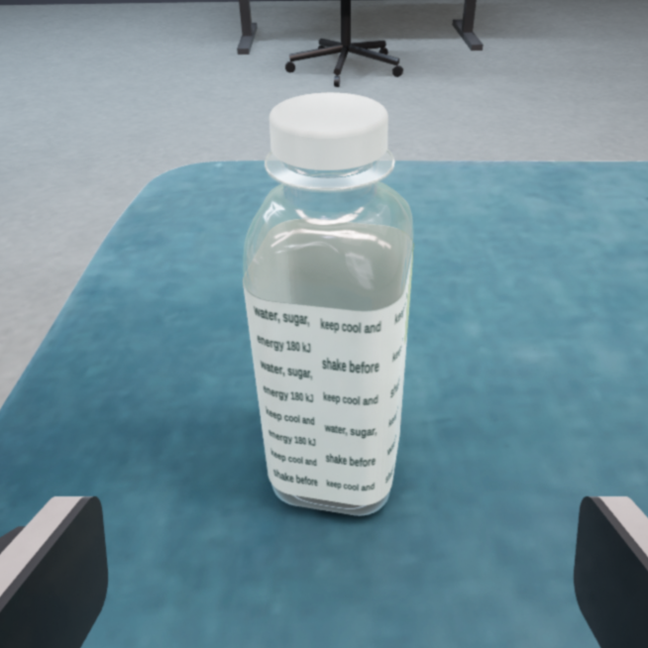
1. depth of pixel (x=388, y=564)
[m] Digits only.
0.270
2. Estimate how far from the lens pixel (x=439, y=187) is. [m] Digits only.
0.553
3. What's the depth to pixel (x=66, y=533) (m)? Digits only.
0.097
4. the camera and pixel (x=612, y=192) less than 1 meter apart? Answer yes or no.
Yes.
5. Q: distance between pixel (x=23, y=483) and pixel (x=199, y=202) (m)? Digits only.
0.298
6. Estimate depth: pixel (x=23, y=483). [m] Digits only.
0.311
